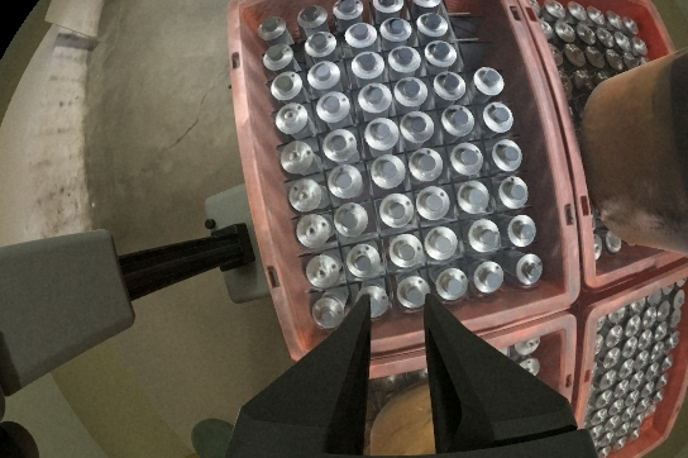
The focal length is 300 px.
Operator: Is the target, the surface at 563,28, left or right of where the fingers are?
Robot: For the surface at 563,28, it's right.
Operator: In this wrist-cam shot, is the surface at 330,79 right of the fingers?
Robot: Nope
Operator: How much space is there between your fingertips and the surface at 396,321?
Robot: It's 184 millimeters.
